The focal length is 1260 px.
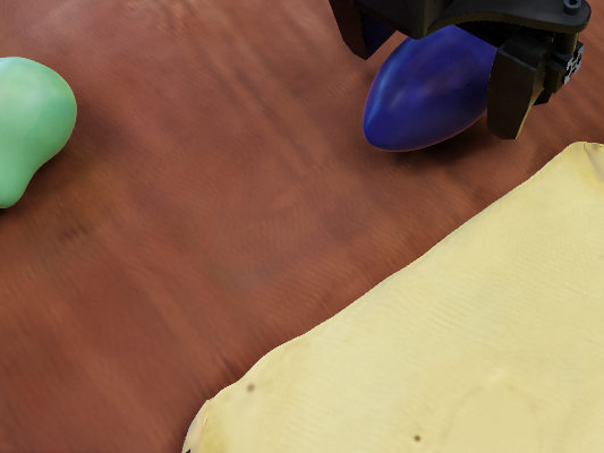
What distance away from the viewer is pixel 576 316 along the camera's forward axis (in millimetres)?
418

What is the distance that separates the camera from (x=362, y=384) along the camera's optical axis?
1.343 feet

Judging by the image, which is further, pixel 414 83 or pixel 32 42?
pixel 32 42

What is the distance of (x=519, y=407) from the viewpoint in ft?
1.319

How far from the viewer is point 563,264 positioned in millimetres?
430

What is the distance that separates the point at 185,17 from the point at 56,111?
0.282 feet

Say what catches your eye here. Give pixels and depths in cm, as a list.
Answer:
- green toy [9, 104]: 43.6 cm

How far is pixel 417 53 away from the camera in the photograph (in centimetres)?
44.0

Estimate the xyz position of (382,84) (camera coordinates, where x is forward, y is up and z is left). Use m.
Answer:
(0.439, 0.050, -0.028)

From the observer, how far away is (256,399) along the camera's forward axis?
403 millimetres

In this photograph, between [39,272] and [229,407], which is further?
[39,272]

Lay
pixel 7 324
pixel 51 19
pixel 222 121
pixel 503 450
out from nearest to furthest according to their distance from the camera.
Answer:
pixel 503 450, pixel 7 324, pixel 222 121, pixel 51 19

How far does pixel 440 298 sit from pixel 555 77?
83mm

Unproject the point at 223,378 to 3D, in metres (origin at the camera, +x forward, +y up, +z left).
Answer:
(0.416, -0.050, 0.026)

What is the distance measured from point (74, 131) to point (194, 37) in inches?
2.46

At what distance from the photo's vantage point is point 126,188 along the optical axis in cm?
46.1

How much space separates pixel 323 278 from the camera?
0.435 metres

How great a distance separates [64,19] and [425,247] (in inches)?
7.07
